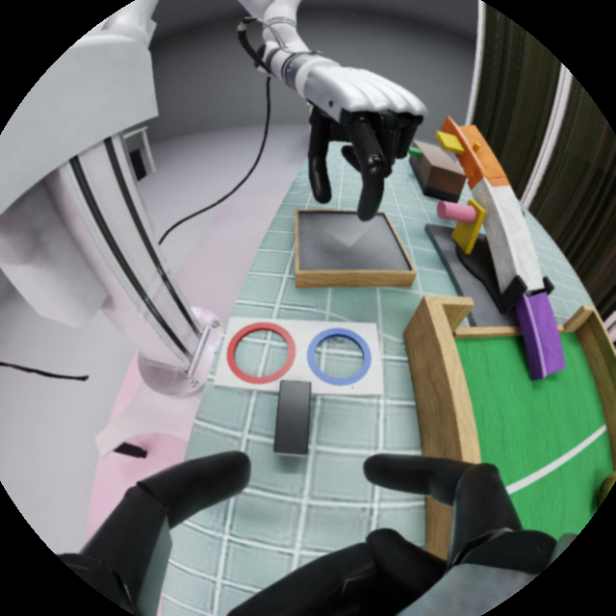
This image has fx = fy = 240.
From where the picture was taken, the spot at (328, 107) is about 0.141m away.
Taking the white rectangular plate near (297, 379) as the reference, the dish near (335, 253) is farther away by 0.085m.
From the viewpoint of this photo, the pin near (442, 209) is 0.228m away.
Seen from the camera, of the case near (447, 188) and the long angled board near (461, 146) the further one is the case.
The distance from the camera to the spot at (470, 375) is 0.172m.
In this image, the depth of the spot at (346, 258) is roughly 0.250m.
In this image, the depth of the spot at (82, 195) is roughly 0.134m.
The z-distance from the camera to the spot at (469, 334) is 0.190m.
